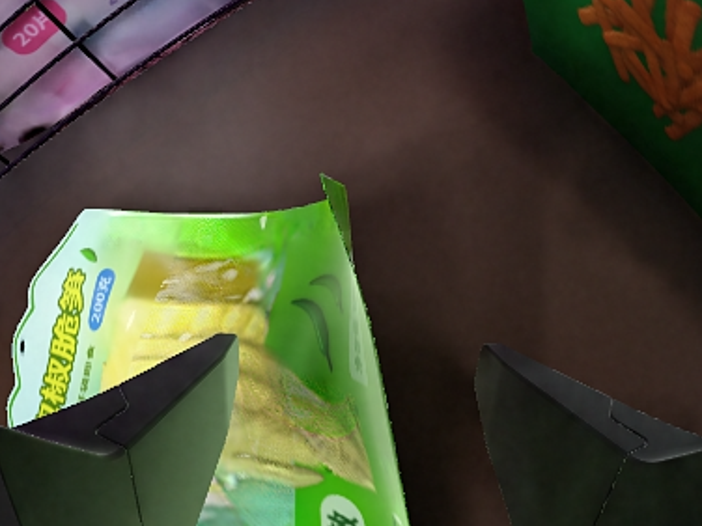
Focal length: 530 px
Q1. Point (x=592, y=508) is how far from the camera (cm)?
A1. 6.2 centimetres.

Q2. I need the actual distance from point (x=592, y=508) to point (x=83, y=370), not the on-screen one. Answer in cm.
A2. 18.4 centimetres.

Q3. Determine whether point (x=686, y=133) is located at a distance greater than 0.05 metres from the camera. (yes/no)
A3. Yes.

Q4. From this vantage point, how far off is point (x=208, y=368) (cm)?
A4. 8.3 centimetres.

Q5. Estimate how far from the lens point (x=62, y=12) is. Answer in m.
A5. 0.219 metres.

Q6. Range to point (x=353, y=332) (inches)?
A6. 4.8 inches.

